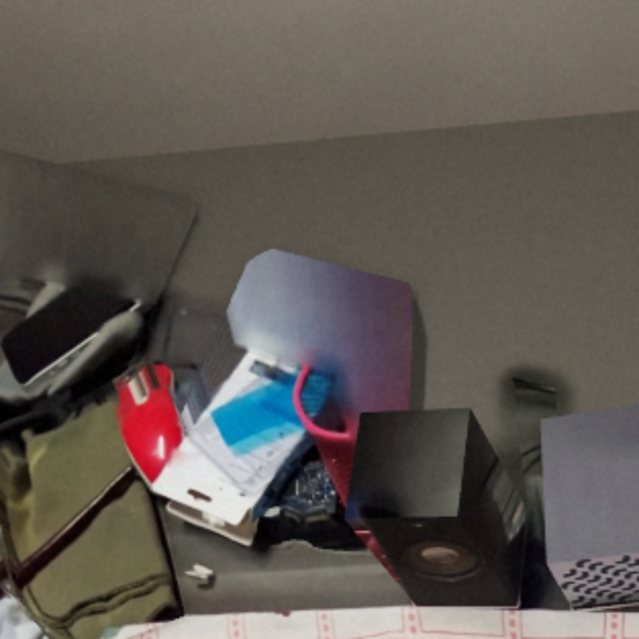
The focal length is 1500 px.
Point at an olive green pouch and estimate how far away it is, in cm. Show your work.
Pixel: (60, 505)
Edges: (6, 551), (154, 498)
Size in the image = √((154 − 6)² + (551 − 498)²) = 157 px
Physical size ≈ 14.3 cm
Depth = focal length × physical size ÷ size in the image = 1500 × 14.3 ÷ 157 = 136.6 cm
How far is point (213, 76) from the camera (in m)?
1.63
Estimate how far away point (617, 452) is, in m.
1.11
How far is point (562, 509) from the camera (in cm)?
110.0
